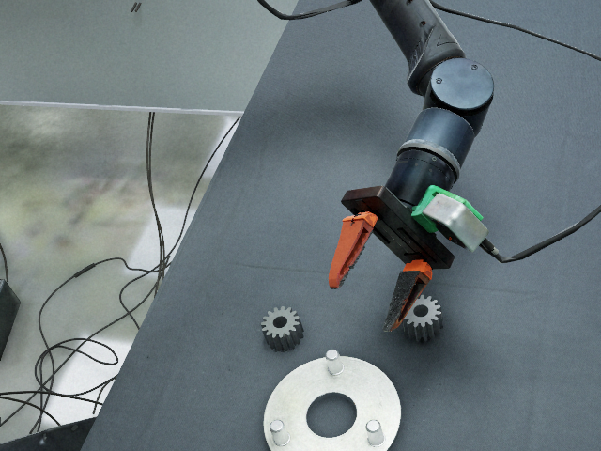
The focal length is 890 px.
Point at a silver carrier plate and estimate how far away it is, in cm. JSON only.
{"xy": [288, 435], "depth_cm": 86.7}
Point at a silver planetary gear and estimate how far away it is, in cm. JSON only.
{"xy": [420, 320], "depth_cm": 90.9}
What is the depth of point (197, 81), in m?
1.989
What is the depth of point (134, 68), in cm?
201.9
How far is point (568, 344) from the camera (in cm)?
88.6
